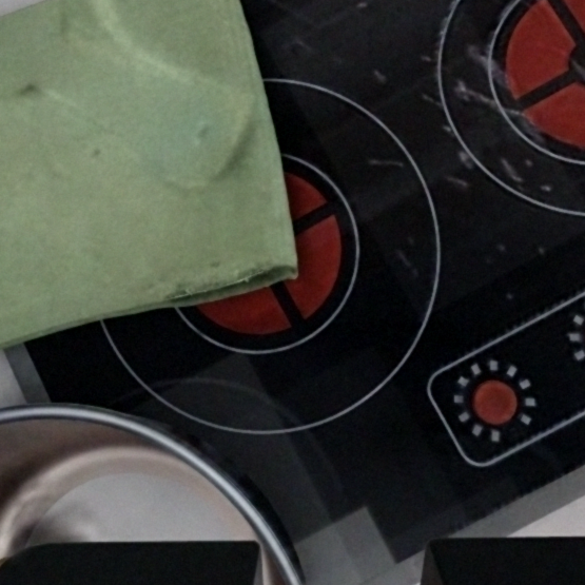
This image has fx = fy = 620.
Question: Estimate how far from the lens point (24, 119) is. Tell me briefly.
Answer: Somewhere near 193 mm.

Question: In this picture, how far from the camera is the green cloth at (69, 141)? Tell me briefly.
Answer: About 190 mm.

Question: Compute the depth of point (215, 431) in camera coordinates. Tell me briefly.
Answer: Looks like 184 mm.

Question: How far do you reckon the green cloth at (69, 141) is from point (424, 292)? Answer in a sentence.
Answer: They're about 116 mm apart.

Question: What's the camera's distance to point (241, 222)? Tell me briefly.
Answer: Looks like 180 mm.

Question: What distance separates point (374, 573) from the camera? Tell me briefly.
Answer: Approximately 175 mm.

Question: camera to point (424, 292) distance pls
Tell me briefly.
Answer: Roughly 179 mm.

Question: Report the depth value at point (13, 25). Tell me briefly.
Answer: About 197 mm.

